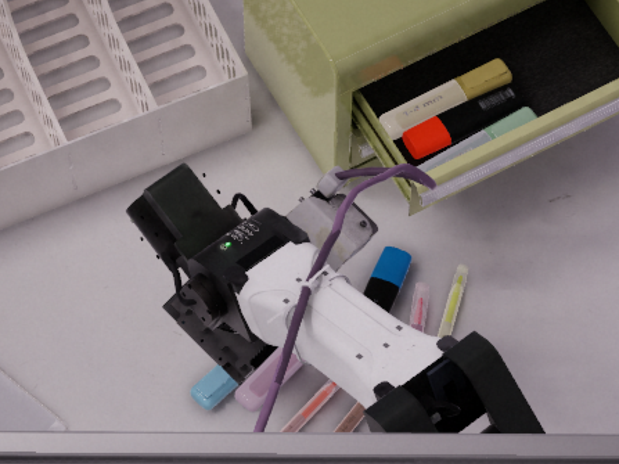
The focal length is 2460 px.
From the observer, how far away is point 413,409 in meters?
1.522

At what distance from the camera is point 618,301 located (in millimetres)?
2061

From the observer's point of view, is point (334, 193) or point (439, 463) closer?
point (439, 463)

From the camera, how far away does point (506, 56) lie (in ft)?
6.807

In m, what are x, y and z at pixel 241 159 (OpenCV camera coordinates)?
(-0.059, -0.062, 2.126)

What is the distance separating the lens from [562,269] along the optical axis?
207.6 cm

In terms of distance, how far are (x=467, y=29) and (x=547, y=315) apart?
0.251m

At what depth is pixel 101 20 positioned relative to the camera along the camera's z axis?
213.6 cm

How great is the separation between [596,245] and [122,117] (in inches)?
16.68

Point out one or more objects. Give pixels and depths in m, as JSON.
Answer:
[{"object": "black highlighter", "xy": [459, 125], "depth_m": 2.022}, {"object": "yellow capped highlighter", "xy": [436, 103], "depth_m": 2.034}, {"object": "white file rack", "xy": [133, 150], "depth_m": 2.080}]

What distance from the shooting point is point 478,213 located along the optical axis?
210.1 centimetres

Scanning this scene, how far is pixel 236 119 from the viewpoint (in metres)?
2.112

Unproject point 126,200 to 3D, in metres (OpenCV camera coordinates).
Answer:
(-0.156, -0.027, 2.107)

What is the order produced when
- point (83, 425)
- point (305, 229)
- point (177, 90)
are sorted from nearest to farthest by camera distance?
point (305, 229) < point (83, 425) < point (177, 90)

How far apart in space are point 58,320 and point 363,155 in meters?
0.288

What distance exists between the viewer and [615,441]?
3.191 ft

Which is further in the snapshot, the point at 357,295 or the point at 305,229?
the point at 305,229

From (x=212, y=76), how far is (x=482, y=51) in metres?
0.246
